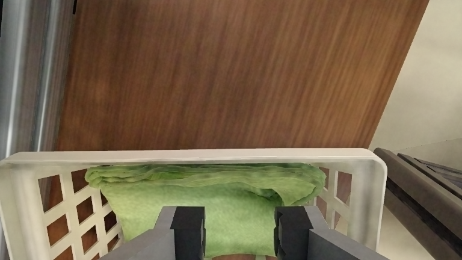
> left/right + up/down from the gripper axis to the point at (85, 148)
Needs 3.4 inches left and 0.2 inches up to point at the point at (85, 148).
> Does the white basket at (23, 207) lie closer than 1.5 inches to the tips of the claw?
No.
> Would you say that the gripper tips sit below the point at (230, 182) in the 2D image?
Yes.
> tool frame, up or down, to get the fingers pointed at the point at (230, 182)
To aim directly at the point at (230, 182), the end effector must shift, in its own frame, down.
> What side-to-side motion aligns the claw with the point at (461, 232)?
Probably 5.4 inches right.
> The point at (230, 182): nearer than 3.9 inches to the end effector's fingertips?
Yes.
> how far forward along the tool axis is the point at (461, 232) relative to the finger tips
Still 2.8 inches.
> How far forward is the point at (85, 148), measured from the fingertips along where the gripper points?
About 2.7 inches along the axis.
